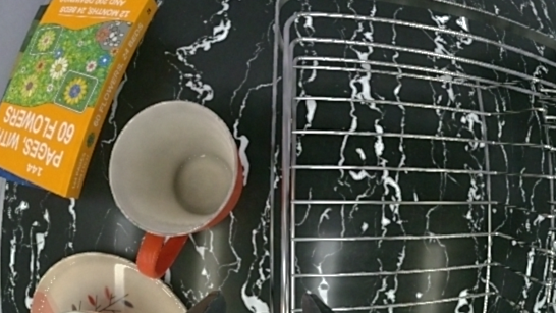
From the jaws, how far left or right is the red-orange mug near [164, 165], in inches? left: 3.3 in
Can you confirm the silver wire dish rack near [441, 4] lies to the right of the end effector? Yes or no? yes
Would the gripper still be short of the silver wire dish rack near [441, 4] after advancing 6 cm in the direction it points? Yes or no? yes
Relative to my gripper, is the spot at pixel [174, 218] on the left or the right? left
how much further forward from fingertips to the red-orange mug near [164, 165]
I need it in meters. approximately 0.134 m
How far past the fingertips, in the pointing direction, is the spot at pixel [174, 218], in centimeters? approximately 9.5 cm
